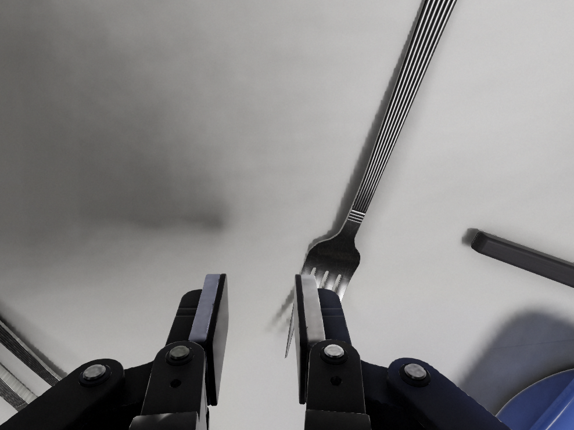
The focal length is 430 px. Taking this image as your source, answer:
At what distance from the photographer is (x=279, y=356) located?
0.784 ft

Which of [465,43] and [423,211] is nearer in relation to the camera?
[465,43]

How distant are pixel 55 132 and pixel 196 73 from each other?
70 millimetres

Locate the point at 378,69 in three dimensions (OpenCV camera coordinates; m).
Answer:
(0.039, -0.062, 0.183)

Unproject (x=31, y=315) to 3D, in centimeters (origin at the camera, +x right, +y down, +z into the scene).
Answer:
(-13.8, 5.4, 22.6)

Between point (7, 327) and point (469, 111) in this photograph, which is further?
point (7, 327)

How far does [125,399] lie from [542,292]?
8.42 inches

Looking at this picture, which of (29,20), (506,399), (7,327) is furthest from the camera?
(506,399)

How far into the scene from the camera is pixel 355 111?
0.189 meters

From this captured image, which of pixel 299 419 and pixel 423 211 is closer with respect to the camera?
pixel 423 211

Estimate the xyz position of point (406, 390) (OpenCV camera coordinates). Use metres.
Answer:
(0.026, 0.039, 0.094)

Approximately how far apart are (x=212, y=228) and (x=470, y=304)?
141mm

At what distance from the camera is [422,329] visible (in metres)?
0.234

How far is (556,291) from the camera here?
0.226 m

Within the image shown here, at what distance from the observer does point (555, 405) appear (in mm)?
200

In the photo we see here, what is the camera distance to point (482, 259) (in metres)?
0.218

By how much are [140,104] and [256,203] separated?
0.068 m

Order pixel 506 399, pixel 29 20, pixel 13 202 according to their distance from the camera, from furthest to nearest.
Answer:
pixel 506 399 > pixel 13 202 > pixel 29 20

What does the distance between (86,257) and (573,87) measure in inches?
9.39

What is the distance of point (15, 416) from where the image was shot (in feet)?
0.280

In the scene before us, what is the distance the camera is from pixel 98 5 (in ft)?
0.562

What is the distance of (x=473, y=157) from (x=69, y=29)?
0.601 feet

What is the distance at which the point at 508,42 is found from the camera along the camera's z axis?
0.180 meters
